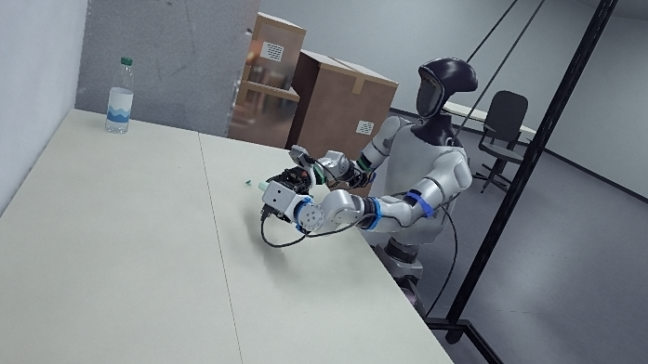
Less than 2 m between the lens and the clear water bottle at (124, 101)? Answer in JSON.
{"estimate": true}
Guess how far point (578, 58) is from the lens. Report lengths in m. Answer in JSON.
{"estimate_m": 1.71}
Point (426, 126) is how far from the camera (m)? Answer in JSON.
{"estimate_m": 1.13}
